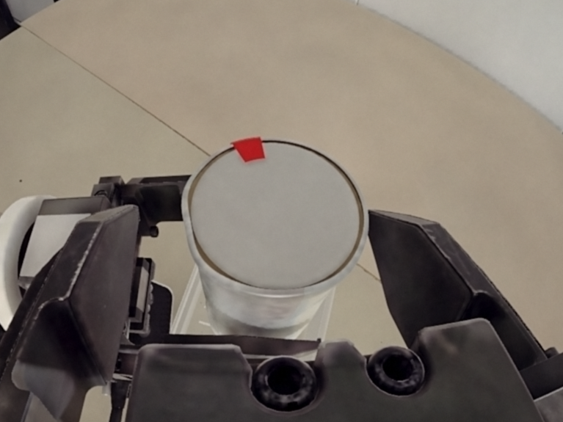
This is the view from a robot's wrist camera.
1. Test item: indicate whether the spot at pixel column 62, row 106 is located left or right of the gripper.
left
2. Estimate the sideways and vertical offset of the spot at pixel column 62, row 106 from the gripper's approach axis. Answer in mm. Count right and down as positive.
[-204, 45]
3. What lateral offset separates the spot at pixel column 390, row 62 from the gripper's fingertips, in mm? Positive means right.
216
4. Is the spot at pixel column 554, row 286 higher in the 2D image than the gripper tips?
no
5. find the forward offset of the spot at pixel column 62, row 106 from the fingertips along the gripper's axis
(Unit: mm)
314
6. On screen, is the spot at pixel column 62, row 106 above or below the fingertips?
above
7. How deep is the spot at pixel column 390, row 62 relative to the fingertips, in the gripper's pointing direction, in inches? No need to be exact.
15
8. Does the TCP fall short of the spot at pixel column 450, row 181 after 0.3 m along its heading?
no
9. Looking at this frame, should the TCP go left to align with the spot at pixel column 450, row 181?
no
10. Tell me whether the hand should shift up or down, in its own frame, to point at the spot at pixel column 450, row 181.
down
